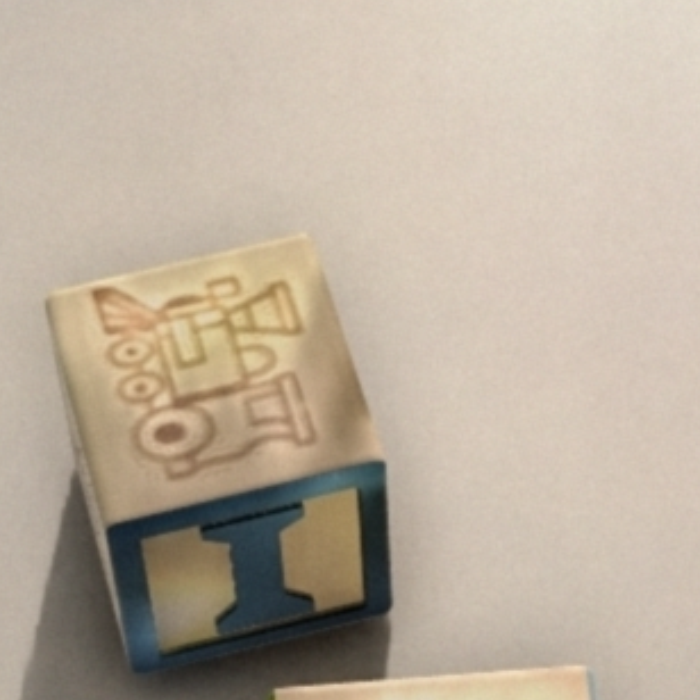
Input: distance from camera to the train picture letter block at pixel (212,523)? [inches] Use a full sentence.
Output: The estimated depth of the train picture letter block at pixel (212,523) from the camera is 12 inches.
Input: Give me the range from the camera to point (669,114). [inches] Use a full sentence.
Output: The camera is separated from point (669,114) by 15 inches.
Input: Determine whether point (123,439) or point (596,80) is closer to the camera. Use a full sentence.
Output: Point (123,439) and point (596,80) differ in depth, and the closer of them is point (123,439).
Input: From the camera, how far is point (169,323)? [inches] Use a full sentence.
Output: The distance from the camera to point (169,323) comes out to 13 inches.
Input: At what distance from the camera does point (153,655) appear? [inches] Use a full sentence.
Output: Point (153,655) has a depth from the camera of 13 inches.
